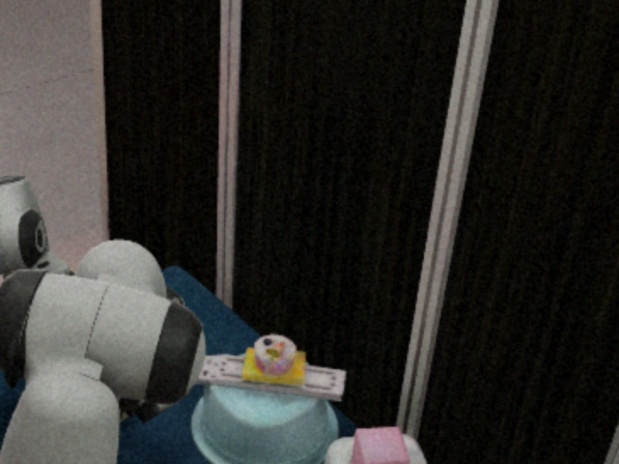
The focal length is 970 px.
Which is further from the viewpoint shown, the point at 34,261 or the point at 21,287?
the point at 34,261

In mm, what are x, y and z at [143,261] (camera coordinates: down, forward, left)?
(32, 1032, 178)

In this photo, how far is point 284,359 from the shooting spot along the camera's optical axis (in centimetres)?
159.2

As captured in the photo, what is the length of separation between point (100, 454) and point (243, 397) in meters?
0.741

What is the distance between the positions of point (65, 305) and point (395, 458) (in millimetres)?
679

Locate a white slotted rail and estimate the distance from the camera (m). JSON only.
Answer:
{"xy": [321, 386], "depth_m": 1.613}

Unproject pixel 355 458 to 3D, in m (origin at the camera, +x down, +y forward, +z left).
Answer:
(0.345, 1.482, -0.070)

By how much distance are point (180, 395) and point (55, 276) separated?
0.171 metres

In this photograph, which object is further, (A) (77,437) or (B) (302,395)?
(B) (302,395)

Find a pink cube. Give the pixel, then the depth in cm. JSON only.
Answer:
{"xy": [370, 458], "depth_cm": 142.9}

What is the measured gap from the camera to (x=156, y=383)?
0.927 m

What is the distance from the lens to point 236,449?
1588mm

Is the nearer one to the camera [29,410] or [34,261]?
[29,410]

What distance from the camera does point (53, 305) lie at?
0.918 meters

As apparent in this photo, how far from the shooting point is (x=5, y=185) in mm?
1545

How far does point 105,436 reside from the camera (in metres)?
0.874

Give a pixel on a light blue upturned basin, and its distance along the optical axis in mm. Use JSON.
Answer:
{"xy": [302, 429], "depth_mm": 1591}

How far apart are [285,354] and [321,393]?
0.087m

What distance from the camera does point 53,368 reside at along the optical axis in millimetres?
900

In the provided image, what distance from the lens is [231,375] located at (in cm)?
162.0
